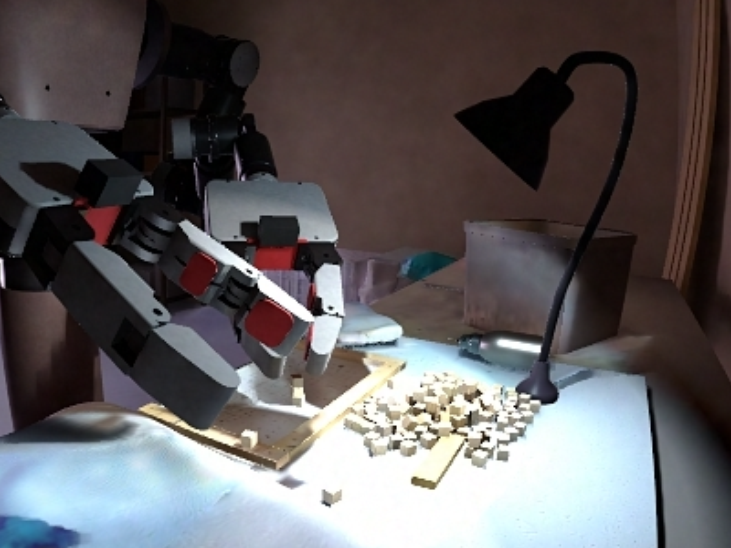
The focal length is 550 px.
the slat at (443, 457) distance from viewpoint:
0.419 m
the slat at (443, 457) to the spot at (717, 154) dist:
1.558 m
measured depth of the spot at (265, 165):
0.691 m
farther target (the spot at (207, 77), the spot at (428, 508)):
The spot at (207, 77)
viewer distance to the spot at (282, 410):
0.508 m
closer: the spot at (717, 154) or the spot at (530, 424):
The spot at (530, 424)
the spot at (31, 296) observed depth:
0.649 m
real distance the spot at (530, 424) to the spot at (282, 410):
0.236 m
